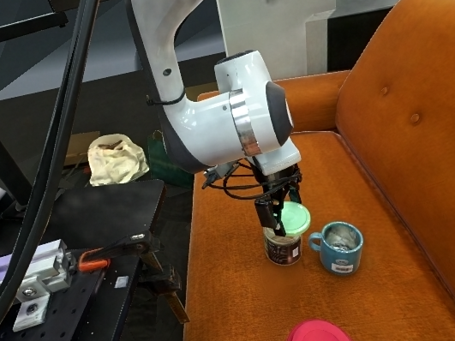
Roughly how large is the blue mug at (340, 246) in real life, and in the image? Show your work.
Actual size ≈ 10.7 cm
Edges: (321, 261), (360, 232)
Apparent size = √((360 − 321)² + (261 − 232)²) = 49 px
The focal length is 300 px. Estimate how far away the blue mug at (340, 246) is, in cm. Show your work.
Depth = focal length × actual size / apparent size = 300 × 10.7 / 49 = 65.5 cm
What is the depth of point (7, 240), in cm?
49.9
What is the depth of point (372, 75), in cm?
95.5
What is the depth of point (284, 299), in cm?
63.0
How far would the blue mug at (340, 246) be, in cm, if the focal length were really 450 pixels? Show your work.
Depth = focal length × actual size / apparent size = 450 × 10.7 / 49 = 98.3 cm
